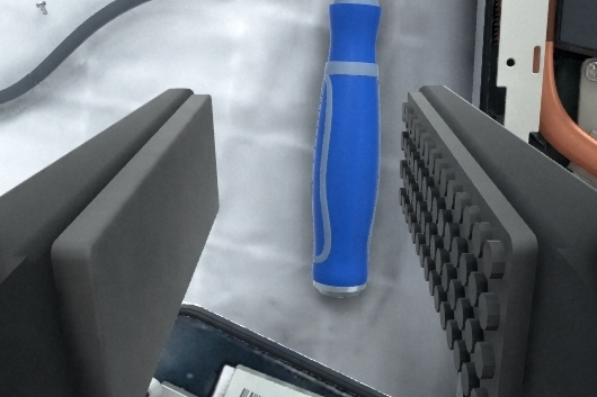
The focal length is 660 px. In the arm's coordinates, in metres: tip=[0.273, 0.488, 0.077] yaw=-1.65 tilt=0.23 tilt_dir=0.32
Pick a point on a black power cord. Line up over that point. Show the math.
Black power cord: pixel (112, 8)
Going straight down, the gripper lands at: (340, 134)
Offset right in the image ~ -0.069 m
Offset up in the image ~ 0.040 m
Image right, in the arm's axes = (cos(yaw), sin(yaw)) = (cos(-1.65), sin(-1.65)) = (-0.079, -0.997)
Image up, in the arm's axes = (-sin(yaw), cos(yaw)) = (0.997, -0.079)
Move = offset right * image right + offset up * image up = -0.069 * (-0.079, -0.997) + 0.040 * (0.997, -0.079) = (0.045, 0.066) m
New position = tip + move = (0.273, 0.488) + (0.045, 0.066) = (0.318, 0.554) m
Distance to move = sqrt(0.045**2 + 0.066**2) = 0.080 m
Lined up before the move (within 0.02 m)? 0.080 >= 0.02, so no
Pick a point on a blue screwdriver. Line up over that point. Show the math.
Blue screwdriver: pixel (342, 271)
Going straight down, the gripper lands at: (340, 134)
Offset right in the image ~ -0.001 m
Offset up in the image ~ -0.044 m
Image right, in the arm's axes = (cos(yaw), sin(yaw)) = (cos(-1.65), sin(-1.65)) = (-0.079, -0.997)
Image up, in the arm's axes = (-sin(yaw), cos(yaw)) = (0.997, -0.079)
Move = offset right * image right + offset up * image up = -0.001 * (-0.079, -0.997) + (-0.044) * (0.997, -0.079) = (-0.044, 0.004) m
New position = tip + move = (0.273, 0.488) + (-0.044, 0.004) = (0.229, 0.492) m
Distance to move = sqrt((-0.044)**2 + 0.004**2) = 0.044 m
Lined up before the move (within 0.02 m)? 0.044 >= 0.02, so no
